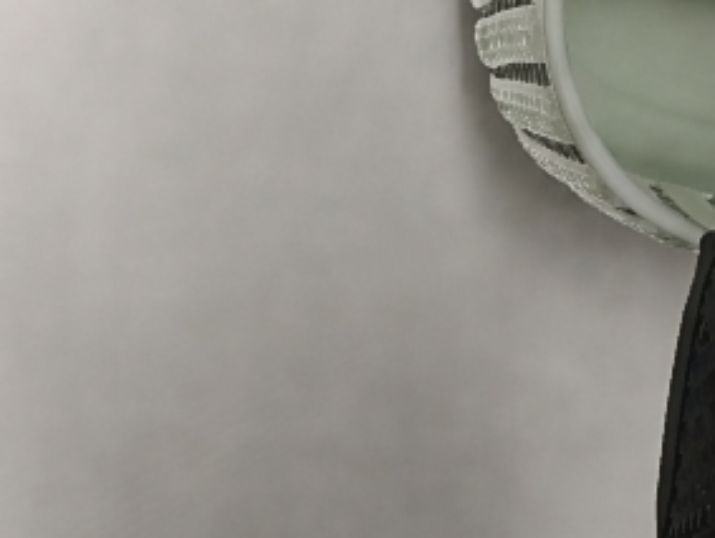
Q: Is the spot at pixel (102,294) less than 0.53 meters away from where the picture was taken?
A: Yes.
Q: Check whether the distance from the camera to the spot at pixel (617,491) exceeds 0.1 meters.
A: Yes.
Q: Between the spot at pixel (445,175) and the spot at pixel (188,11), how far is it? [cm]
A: 5.7 centimeters.
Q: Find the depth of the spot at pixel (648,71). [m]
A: 0.333 meters.
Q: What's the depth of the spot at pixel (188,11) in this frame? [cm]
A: 32.0 centimeters.
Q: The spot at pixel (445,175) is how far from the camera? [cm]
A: 33.2 centimeters.
